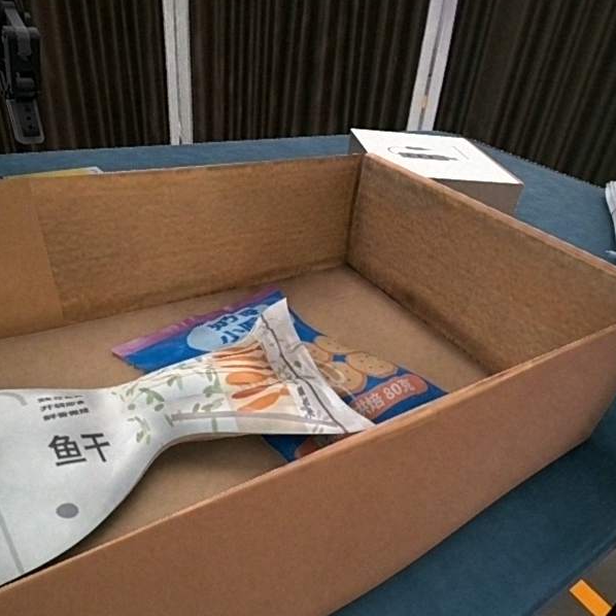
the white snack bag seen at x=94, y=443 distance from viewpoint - 23.6 centimetres.
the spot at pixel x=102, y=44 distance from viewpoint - 95.8 centimetres.
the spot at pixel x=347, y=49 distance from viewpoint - 109.9 centimetres.
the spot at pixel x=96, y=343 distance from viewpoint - 34.3 centimetres.
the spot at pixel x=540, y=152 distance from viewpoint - 107.8 centimetres.
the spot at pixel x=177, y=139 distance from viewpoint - 112.5 centimetres.
